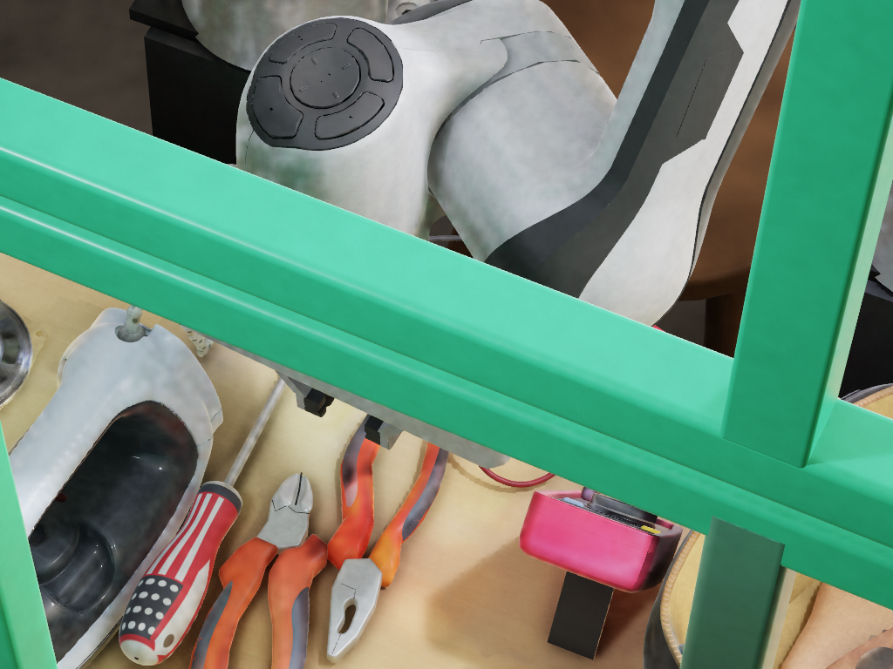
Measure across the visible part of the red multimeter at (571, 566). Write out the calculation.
True span ≈ 6.4 cm
Edges: (519, 545), (635, 592)
Span in the image = √((635 − 519)² + (592 − 545)²) = 125 px
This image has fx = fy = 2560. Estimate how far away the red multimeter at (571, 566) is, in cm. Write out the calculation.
Distance from the camera = focal length × true span / span in the image = 2560 × 6.4 / 125 = 131.1 cm
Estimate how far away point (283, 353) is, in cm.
57.1
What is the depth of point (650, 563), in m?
1.311
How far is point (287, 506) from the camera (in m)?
1.433
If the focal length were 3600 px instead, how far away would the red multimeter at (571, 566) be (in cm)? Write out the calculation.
Distance from the camera = focal length × true span / span in the image = 3600 × 6.4 / 125 = 184.3 cm
